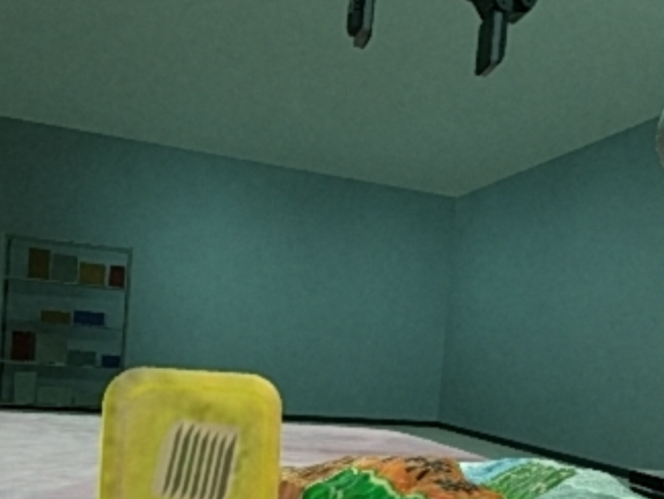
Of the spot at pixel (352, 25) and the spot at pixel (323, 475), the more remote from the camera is the spot at pixel (352, 25).
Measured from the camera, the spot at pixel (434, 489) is 31 cm away.
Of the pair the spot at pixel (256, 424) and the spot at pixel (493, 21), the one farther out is the spot at pixel (493, 21).
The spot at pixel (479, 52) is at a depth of 52 cm.
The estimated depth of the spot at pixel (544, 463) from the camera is 47 cm.
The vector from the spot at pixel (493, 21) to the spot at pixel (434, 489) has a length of 34 cm.
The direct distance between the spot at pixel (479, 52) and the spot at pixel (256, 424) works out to 36 cm.
